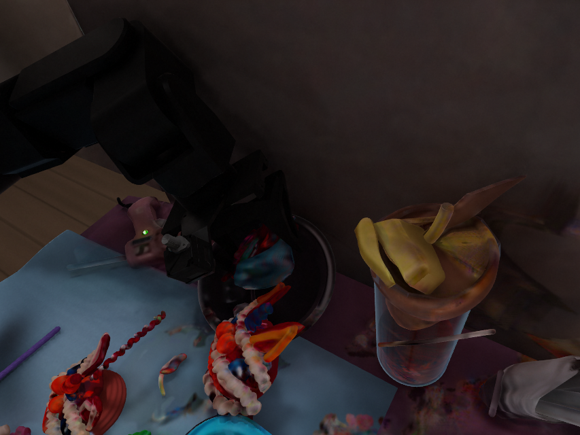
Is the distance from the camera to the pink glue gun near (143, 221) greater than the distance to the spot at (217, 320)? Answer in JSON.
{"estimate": true}
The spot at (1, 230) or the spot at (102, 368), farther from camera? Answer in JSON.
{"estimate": "spot at (1, 230)"}
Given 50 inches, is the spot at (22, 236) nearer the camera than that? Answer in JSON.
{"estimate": false}
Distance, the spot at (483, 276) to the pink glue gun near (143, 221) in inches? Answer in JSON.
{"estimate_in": 17.4}
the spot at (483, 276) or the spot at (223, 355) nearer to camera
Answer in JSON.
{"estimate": "spot at (483, 276)"}
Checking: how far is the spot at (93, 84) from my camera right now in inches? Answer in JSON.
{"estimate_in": 13.3}
